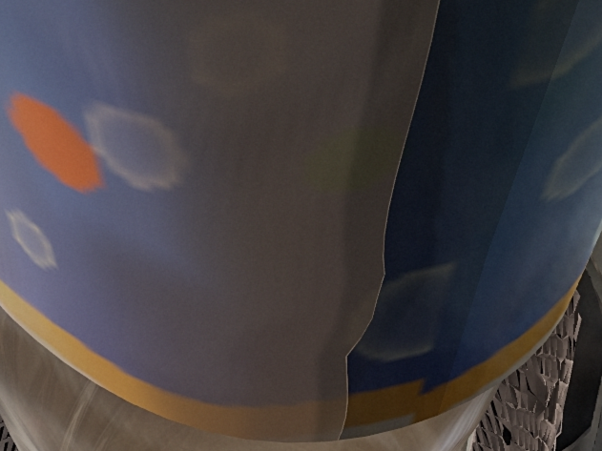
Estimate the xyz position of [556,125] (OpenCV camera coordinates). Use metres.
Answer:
(0.013, -0.005, 0.052)

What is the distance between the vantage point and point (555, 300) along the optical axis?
7.3cm

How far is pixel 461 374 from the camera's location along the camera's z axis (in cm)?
7.1

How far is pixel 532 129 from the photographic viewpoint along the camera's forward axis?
0.168ft

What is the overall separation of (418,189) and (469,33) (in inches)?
0.41

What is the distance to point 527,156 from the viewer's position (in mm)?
53

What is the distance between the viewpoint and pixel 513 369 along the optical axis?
77 millimetres

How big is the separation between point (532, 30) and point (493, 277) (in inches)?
0.84

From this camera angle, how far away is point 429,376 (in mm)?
69

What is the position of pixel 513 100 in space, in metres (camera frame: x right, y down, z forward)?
(0.010, -0.006, 0.049)

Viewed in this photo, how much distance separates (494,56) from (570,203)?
0.02 m

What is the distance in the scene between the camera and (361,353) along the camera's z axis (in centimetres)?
6.4

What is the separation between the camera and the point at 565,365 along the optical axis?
9.2 cm

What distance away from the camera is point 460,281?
0.06m

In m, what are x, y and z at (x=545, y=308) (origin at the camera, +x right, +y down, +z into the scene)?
(0.018, 0.006, 0.072)
